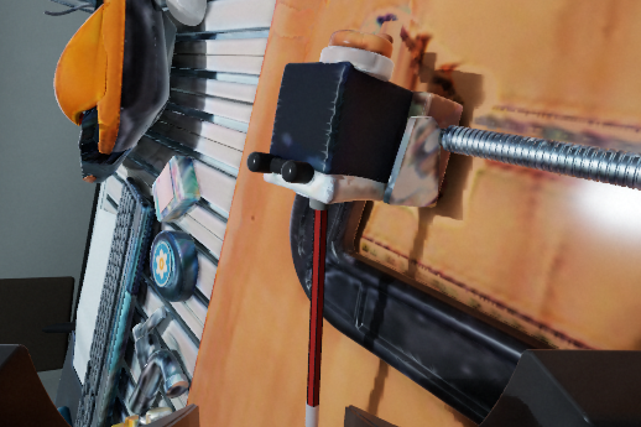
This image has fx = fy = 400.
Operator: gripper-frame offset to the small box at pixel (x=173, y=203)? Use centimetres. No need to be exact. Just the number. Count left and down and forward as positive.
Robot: (11, 5, 29)
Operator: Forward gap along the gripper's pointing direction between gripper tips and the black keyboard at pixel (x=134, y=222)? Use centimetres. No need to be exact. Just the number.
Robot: 36
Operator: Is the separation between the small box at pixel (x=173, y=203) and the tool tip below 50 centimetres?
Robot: Yep.
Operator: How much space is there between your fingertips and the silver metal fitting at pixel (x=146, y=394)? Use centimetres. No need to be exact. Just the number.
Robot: 37
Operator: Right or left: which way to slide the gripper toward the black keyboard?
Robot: left
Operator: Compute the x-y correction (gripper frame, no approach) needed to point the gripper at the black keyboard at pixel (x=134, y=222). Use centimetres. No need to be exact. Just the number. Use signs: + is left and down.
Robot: (18, 11)
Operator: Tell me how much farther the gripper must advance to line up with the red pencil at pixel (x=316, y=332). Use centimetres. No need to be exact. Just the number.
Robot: 6
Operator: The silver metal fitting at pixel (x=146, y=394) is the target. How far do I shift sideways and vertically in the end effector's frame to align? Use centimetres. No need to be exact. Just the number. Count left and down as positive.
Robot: (14, 25)
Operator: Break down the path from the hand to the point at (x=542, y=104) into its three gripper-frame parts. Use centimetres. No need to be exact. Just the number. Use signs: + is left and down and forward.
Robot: (-12, -10, 8)
